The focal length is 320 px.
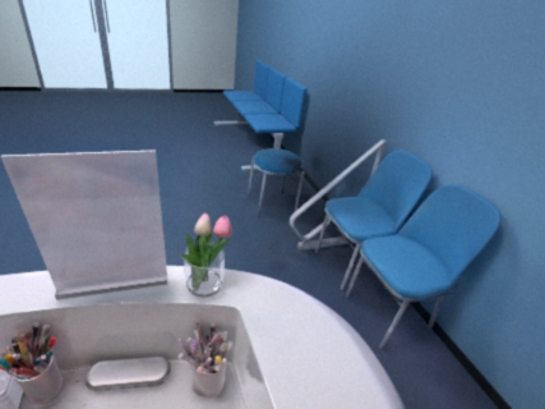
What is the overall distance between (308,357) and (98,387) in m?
0.44

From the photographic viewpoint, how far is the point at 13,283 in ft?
1.99

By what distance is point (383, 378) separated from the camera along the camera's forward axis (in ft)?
1.82

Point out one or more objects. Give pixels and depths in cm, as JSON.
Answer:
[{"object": "grey oval case", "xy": [132, 377], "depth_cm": 65.5}, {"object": "sign stand", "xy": [63, 201], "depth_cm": 49.1}, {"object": "glass vase", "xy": [195, 277], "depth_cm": 60.7}, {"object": "blue chair", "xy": [425, 262], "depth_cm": 162.8}]

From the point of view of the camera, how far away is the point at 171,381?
0.68 metres

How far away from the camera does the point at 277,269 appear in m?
2.10

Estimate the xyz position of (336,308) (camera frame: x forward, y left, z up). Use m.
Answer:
(1.888, -0.368, -0.610)

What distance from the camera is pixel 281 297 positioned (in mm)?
671

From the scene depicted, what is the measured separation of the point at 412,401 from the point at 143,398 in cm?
134.0

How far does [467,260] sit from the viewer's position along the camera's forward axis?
4.848 ft

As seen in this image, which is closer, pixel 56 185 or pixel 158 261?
pixel 56 185

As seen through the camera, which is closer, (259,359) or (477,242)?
(259,359)

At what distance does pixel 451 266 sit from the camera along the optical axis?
158.2 centimetres

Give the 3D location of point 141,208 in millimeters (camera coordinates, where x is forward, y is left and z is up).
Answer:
(545, 233, -8)

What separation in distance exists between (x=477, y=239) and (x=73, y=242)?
1.56 metres

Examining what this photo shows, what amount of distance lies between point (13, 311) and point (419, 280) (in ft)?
4.99

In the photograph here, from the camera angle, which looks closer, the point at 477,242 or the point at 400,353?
the point at 477,242

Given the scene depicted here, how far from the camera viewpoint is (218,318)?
2.144 ft
